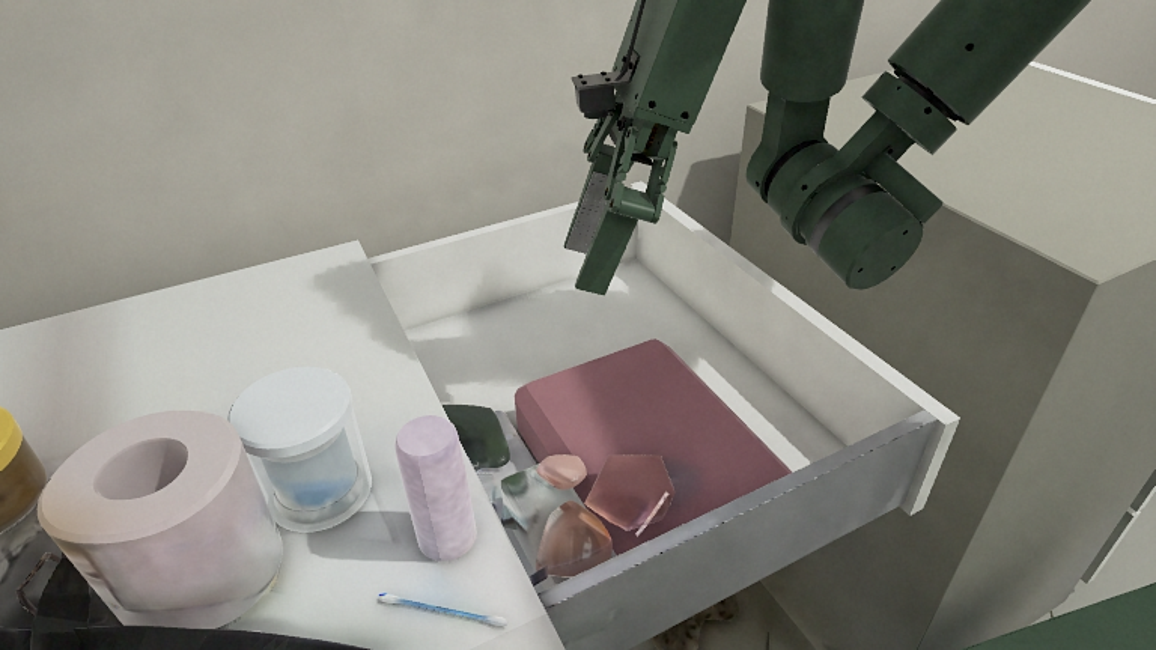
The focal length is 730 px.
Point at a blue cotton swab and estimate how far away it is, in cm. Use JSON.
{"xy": [503, 622], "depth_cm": 42.8}
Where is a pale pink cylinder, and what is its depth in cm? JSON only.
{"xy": [434, 501], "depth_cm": 43.1}
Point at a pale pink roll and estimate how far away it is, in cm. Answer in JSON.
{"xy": [146, 504], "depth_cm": 38.2}
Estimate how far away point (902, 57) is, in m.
0.52
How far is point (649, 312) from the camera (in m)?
0.85
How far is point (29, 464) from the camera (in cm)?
50.2
